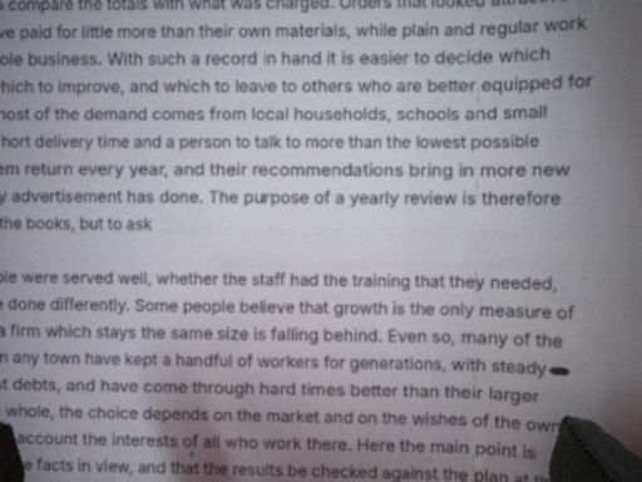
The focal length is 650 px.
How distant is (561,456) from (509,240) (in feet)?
0.143

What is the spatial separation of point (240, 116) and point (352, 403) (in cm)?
6.2

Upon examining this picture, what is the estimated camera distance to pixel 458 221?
0.421 feet

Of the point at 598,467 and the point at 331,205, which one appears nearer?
the point at 598,467

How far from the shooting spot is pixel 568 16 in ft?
0.404

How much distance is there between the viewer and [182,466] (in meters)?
0.132

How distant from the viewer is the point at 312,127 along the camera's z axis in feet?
0.423

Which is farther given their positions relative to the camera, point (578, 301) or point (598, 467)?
point (578, 301)

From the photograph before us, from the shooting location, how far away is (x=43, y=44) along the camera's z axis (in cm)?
13.1

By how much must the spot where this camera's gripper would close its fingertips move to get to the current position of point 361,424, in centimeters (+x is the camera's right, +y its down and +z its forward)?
(1.4, 0.6, 3.0)

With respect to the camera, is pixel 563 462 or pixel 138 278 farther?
pixel 138 278

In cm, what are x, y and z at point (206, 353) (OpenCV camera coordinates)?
(-2.3, 2.3, 13.1)

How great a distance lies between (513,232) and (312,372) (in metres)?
0.048

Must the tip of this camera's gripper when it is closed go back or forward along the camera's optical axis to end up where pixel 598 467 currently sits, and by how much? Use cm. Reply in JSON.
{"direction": "back", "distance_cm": 1.7}

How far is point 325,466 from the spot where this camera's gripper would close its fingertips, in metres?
0.034

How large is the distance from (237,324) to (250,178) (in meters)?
0.029

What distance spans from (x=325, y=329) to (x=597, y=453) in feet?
0.189

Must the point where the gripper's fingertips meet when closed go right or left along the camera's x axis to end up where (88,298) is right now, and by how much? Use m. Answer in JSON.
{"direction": "left", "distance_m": 0.041}

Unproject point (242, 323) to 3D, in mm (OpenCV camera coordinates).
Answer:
(-16, 16, 131)

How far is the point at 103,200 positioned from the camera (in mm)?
131

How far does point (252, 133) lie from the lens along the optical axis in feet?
0.425

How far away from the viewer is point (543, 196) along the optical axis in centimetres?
12.5

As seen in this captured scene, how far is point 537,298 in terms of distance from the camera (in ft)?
0.413

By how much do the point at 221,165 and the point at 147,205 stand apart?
0.056 feet

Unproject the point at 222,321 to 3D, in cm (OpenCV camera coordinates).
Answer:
(-2.0, 1.6, 13.1)
